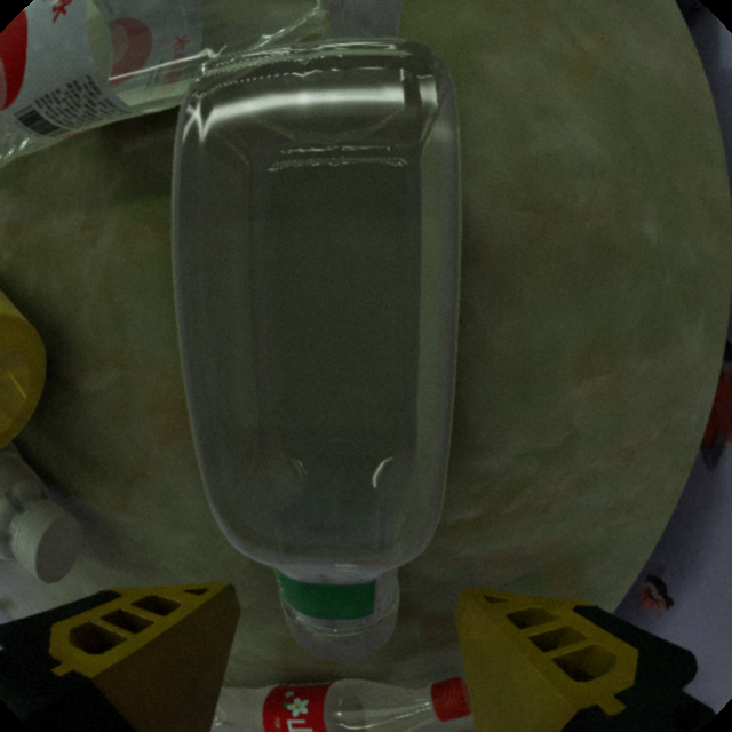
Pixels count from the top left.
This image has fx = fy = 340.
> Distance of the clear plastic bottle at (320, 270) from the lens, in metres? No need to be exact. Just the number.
0.05
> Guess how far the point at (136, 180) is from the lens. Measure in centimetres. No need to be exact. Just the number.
9
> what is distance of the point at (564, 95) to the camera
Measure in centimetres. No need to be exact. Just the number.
8
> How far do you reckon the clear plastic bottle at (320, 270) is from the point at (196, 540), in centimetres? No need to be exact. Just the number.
14
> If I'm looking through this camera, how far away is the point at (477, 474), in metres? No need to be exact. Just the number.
0.12
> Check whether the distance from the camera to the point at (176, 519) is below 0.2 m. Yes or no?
yes
